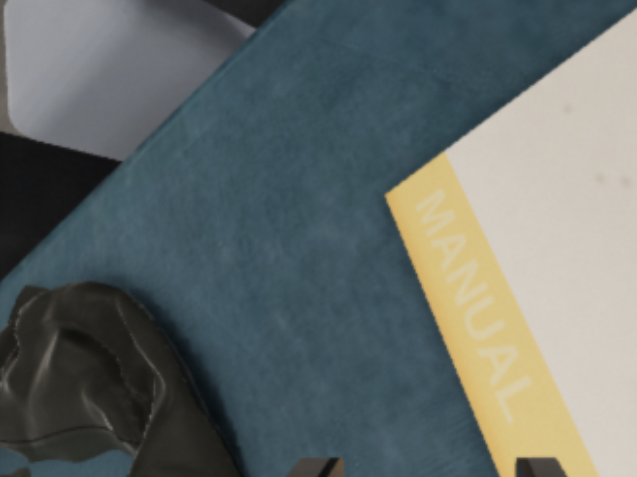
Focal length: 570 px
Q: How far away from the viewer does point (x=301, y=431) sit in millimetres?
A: 315 mm
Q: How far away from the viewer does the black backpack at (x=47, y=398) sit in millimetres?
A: 439 mm
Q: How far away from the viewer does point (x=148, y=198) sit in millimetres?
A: 455 mm
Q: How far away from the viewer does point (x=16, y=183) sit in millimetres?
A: 735 mm
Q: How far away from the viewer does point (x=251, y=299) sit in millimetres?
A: 358 mm
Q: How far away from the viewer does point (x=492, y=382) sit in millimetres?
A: 234 mm
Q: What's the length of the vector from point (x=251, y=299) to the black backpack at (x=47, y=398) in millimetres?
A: 169 mm
